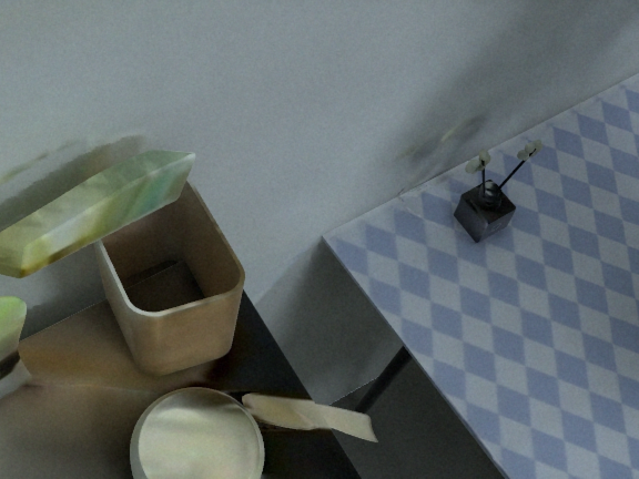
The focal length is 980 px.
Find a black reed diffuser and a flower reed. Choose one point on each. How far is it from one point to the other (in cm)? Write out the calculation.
Black reed diffuser: pixel (482, 212), depth ≈ 106.1 cm
Flower reed: pixel (485, 158), depth ≈ 98.6 cm
Offset in the image plane ≈ 5.5 cm
Depth offset = 106.1 − 98.6 = 7.5 cm
Distance = √(offset in the image plane² + depth offset²) = √(5.5² + 7.5²) = 9.3 cm
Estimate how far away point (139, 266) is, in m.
0.860
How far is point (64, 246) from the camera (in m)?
0.700
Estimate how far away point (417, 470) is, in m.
1.710
